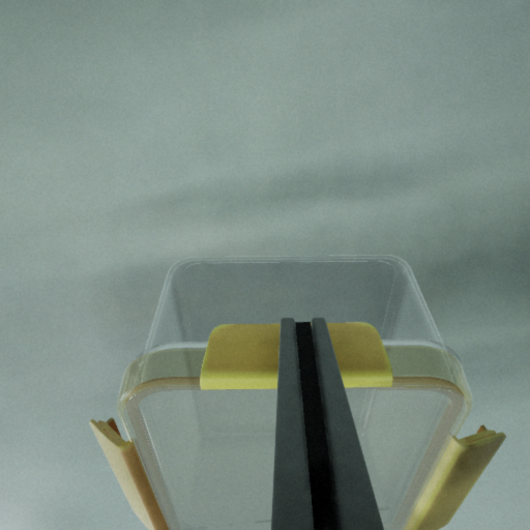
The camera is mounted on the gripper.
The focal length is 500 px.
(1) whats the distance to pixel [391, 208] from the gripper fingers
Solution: 9.3cm
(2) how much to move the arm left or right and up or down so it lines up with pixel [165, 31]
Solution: Left 4.5cm, then up 8.9cm
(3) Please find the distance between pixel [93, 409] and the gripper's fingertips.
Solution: 22.5cm
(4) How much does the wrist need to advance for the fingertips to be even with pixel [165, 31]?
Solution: 6.0cm
